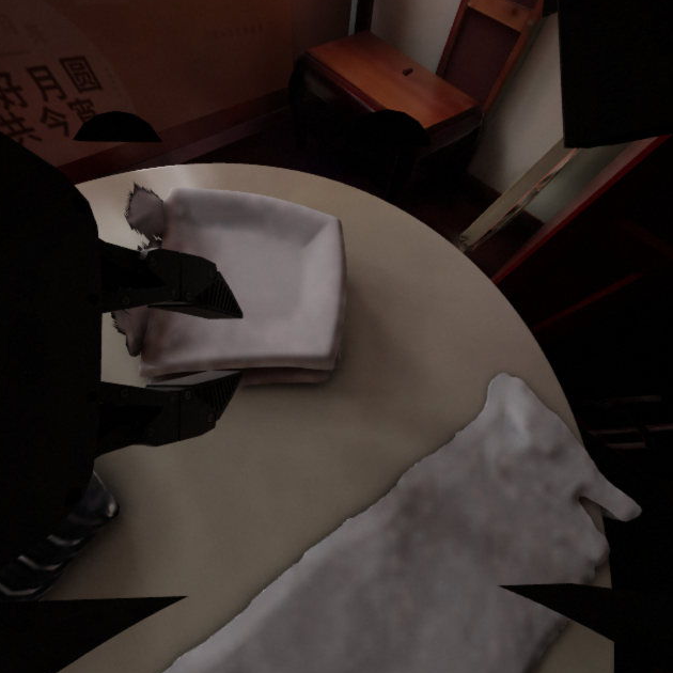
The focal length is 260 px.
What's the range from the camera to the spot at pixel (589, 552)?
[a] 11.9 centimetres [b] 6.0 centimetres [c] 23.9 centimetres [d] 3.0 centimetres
c
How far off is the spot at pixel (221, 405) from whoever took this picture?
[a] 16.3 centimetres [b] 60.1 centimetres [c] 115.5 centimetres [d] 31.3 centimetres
a
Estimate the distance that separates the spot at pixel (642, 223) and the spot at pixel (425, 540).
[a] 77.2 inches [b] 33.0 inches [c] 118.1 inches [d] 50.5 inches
b
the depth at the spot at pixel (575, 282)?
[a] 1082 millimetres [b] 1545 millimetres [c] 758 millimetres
c
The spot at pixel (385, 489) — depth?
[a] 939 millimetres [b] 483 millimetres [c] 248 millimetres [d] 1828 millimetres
c
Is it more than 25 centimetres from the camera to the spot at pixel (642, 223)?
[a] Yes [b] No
a
